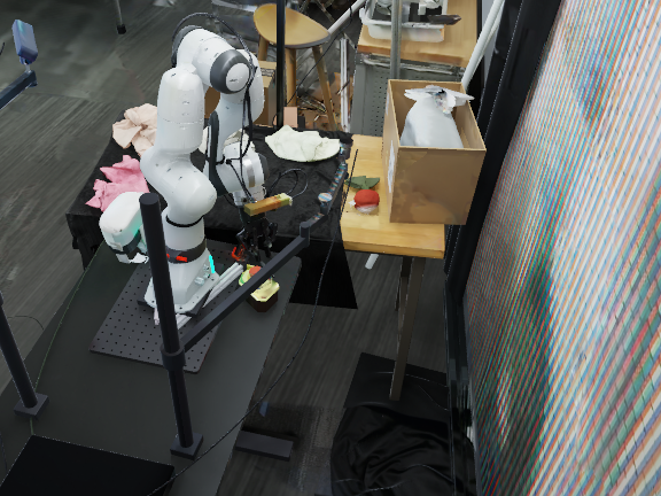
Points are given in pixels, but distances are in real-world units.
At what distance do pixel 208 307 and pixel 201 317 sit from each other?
0.041 meters

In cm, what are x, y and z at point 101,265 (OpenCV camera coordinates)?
(-67.4, 5.2, 221.0)

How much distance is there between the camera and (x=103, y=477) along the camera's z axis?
1673mm

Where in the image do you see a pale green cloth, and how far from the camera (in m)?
(292, 146), 2.648 m

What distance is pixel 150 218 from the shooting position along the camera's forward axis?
49.65 inches

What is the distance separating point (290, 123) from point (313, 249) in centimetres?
119.3

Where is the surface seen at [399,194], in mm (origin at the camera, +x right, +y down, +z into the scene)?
(222, -171, 2341)

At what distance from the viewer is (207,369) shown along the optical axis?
1958 millimetres

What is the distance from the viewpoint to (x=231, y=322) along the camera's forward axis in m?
2.077

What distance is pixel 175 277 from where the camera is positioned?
78.96 inches

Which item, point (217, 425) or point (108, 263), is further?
point (108, 263)

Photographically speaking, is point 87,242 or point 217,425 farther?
point 87,242

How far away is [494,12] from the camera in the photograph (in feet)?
8.861

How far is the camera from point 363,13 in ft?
10.115

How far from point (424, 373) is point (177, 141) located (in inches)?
66.76

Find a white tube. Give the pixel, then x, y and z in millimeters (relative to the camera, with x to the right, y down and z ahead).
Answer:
[475, 55], at (564, -747, 2828)

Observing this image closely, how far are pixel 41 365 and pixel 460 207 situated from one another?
4.336 feet

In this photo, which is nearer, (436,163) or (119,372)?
(119,372)

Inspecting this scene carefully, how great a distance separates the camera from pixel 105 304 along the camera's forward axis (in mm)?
2102
